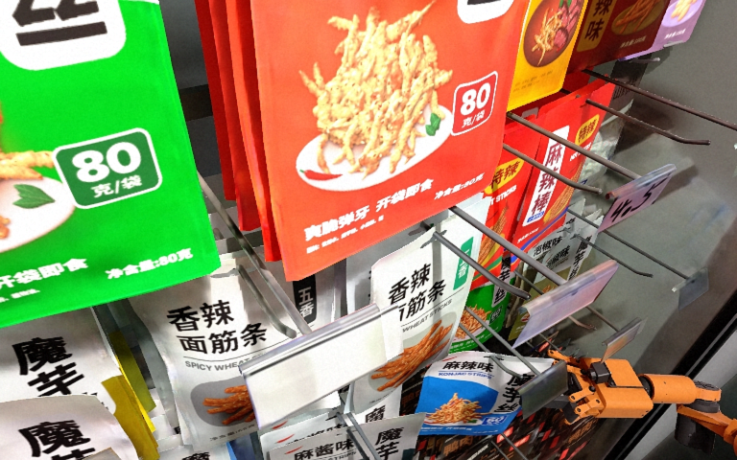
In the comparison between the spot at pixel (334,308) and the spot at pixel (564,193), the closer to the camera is the spot at pixel (334,308).
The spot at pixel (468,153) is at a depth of thirty-two centimetres.
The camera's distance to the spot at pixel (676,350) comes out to ninety-three centimetres.
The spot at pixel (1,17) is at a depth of eighteen centimetres.
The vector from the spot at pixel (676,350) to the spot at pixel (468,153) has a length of eighty-five centimetres.
